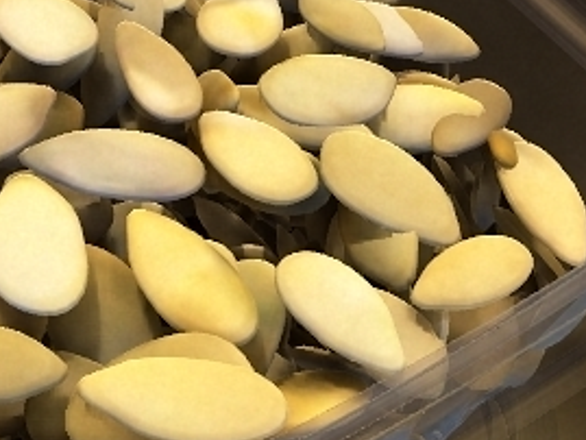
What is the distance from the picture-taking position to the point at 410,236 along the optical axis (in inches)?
5.23

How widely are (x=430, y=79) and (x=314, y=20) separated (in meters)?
0.018

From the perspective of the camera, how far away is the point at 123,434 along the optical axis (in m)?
0.109

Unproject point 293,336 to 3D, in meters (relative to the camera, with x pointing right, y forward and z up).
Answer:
(0.000, 0.144, -0.015)

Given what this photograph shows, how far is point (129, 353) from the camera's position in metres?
0.113

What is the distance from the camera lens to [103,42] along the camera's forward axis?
0.507 ft

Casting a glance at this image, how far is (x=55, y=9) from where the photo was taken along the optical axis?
0.149 metres

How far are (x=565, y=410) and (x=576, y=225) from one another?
0.063 metres

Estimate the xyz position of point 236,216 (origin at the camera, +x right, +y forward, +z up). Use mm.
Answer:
(-7, 149, 0)

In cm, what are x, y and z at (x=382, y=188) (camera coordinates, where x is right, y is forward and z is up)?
(1.0, 13.6, 0.4)

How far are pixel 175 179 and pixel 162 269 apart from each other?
0.014 metres

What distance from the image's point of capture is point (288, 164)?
13.6cm

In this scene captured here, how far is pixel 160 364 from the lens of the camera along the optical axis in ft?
0.368

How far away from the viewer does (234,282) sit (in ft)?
0.399

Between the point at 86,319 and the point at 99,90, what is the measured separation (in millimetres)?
42

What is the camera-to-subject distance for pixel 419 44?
0.524 feet
